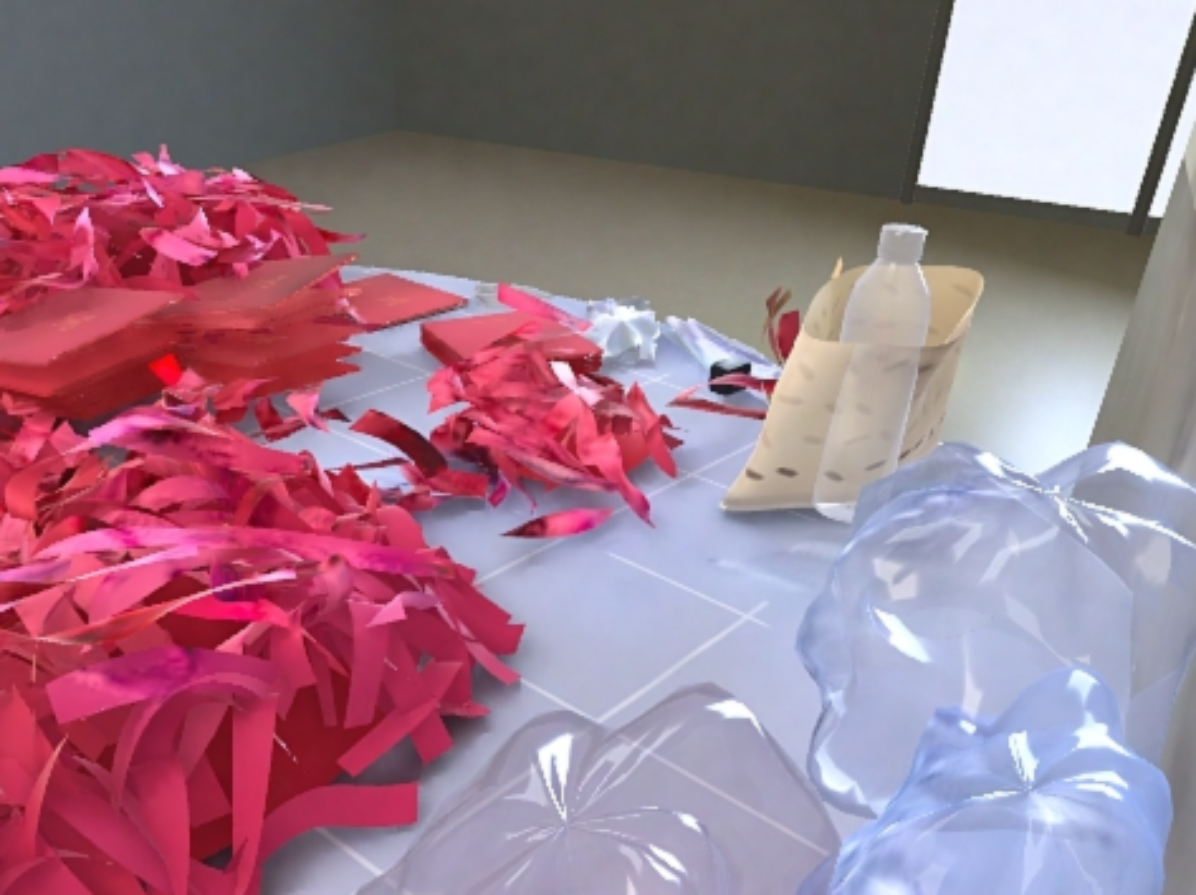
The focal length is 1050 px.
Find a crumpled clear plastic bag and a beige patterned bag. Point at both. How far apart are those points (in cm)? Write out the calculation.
Crumpled clear plastic bag: at (1078, 557), depth ≈ 51.1 cm
Beige patterned bag: at (898, 324), depth ≈ 72.8 cm
Gap in the image plane ≈ 16.9 cm
Depth gap = 72.8 - 51.1 = 21.7 cm
Straight-line distance = √(gap in the image plane² + depth gap²) = √(16.9² + 21.7²) = 27.5 cm
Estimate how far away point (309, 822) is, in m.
0.496
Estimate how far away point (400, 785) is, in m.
0.525
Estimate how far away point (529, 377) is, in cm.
90.4
